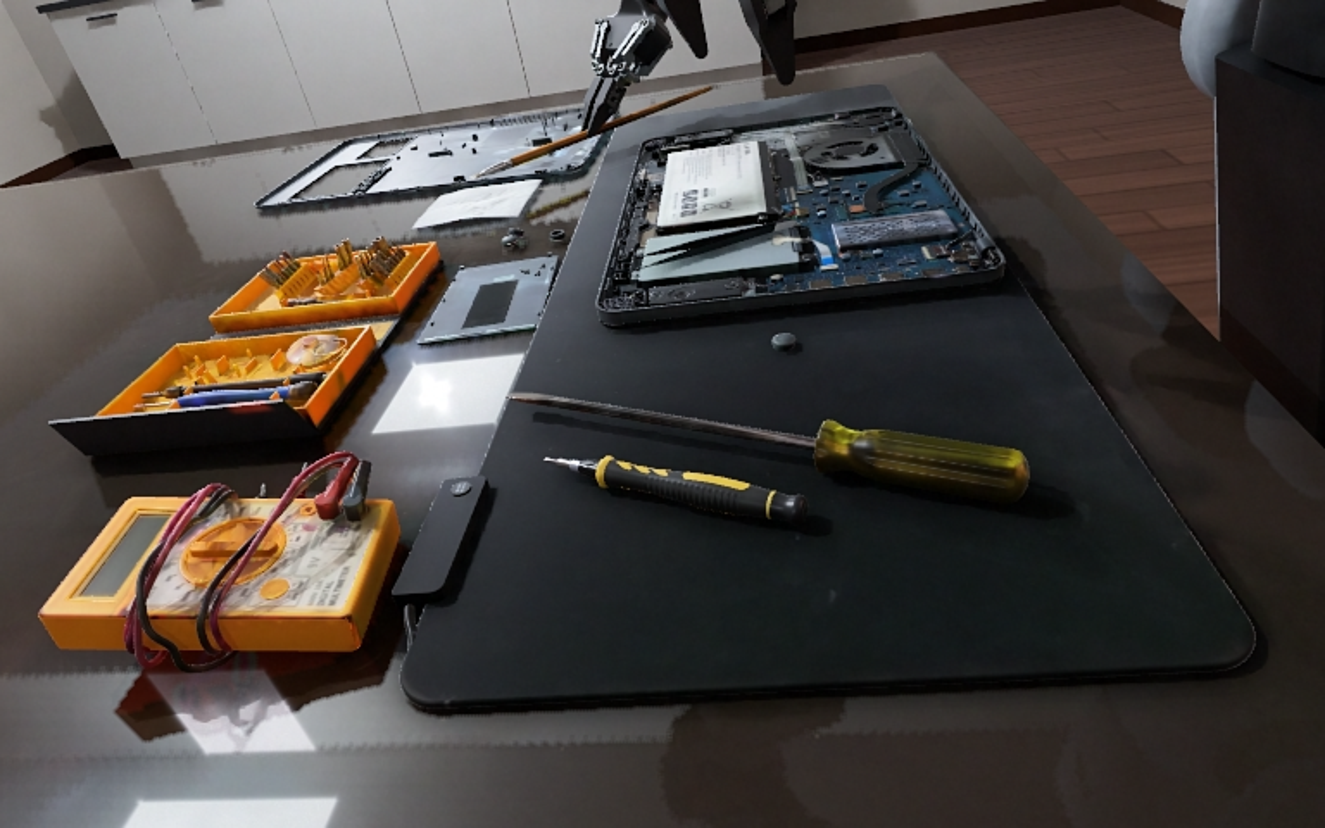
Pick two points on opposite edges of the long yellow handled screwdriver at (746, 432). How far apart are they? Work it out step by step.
True size ≈ 25.9 cm
Endpoints: (509, 393), (1028, 479)
Apparent size = √((1028 - 509)² + (479 - 393)²) = 526 px
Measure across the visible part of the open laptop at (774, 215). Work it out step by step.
True size ≈ 25.5 cm
Endpoints: (616, 233), (960, 195)
Apparent size = √((960 - 616)² + (233 - 195)²) = 346 px
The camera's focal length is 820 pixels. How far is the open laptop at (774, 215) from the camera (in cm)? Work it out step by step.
Distance = focal length × true size / apparent size = 820 × 25.5 / 346 = 60.4 cm
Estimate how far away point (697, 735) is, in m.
0.28
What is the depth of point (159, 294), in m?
0.73
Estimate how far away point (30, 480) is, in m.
0.49
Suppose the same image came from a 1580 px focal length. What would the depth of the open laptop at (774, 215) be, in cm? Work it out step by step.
Distance = focal length × true size / apparent size = 1580 × 25.5 / 346 = 116.4 cm
